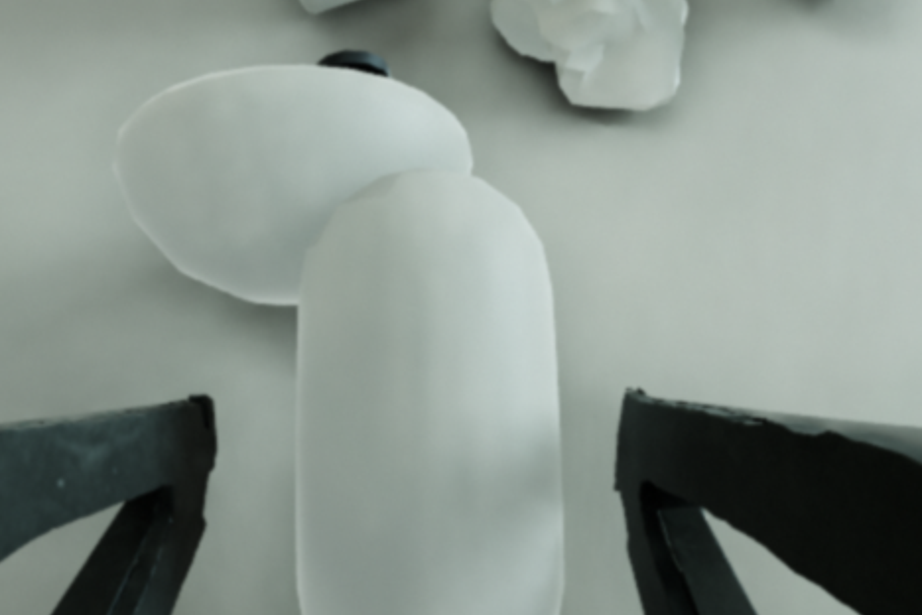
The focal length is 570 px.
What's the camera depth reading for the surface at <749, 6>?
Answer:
Around 13.6 cm.
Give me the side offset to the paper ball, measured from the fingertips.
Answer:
Right: 3.3 cm.
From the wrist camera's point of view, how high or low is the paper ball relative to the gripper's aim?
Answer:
Up: 6.6 cm.
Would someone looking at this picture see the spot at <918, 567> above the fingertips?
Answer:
No.
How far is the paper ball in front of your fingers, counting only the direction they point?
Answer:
Around 4.9 cm.
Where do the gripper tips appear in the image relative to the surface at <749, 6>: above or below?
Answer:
Below.
